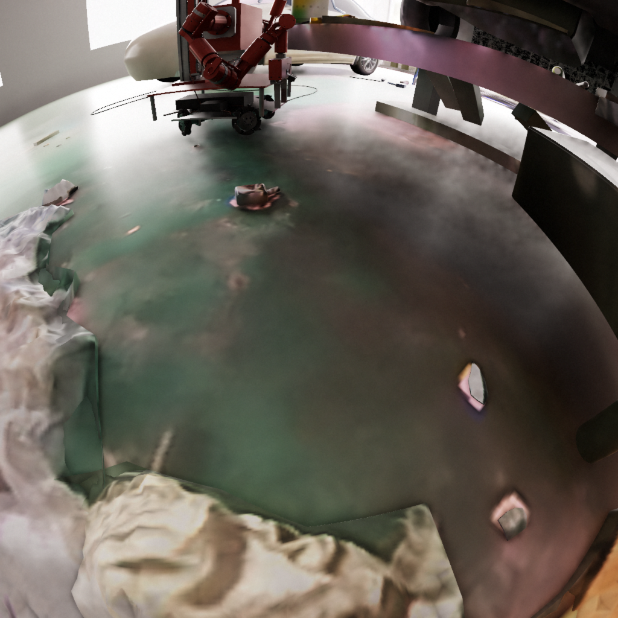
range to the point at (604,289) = 35.8 centimetres.
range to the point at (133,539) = 18.9 centimetres.
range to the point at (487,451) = 40.2 centimetres.
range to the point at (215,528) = 24.7 centimetres.
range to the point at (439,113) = 220.0 centimetres.
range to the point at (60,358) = 41.5 centimetres.
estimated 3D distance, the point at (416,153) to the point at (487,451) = 129.5 centimetres.
